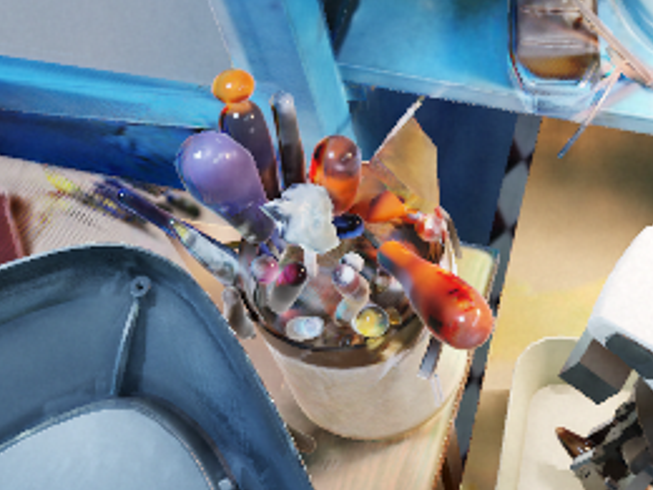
Operator: Could you check which is nearer to the camera, pixel (164, 297) or pixel (538, 435)? Tell me briefly.
Robot: Pixel (164, 297), by the look of it.
Operator: How far does the camera sit from pixel (104, 413)? Tell me briefly.
Robot: Close to 60.8 centimeters.
Operator: depth from camera for pixel (229, 124)
Tell me briefly.
Robot: Approximately 69.2 centimeters.
Operator: Depth estimate for pixel (33, 320), please. Tell me briefly.
Robot: It's about 62.7 centimeters away.
Operator: How distant is pixel (33, 320) from pixel (229, 124)? Tell me briefly.
Robot: I'd say 14.2 centimeters.
Operator: Report the depth value at pixel (380, 332). Tell me briefly.
Robot: I'd estimate 67.4 centimeters.
